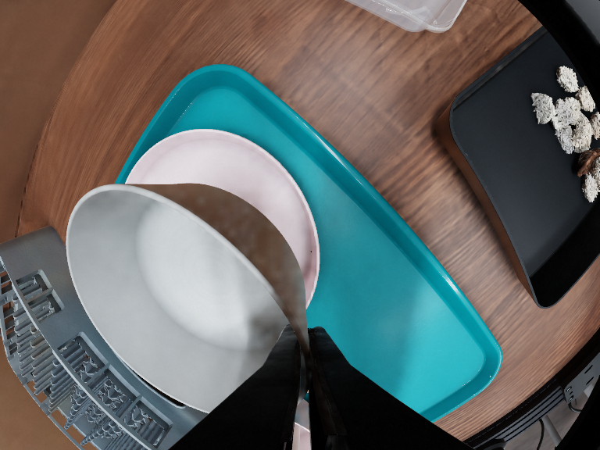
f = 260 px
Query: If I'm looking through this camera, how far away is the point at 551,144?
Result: Approx. 15.0 cm
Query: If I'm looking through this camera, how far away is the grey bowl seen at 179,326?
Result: Approx. 14.2 cm
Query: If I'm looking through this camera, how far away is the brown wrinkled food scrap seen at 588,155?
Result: Approx. 12.4 cm
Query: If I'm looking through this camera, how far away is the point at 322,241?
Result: Approx. 19.9 cm
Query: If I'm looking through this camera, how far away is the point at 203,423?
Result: Approx. 3.3 cm
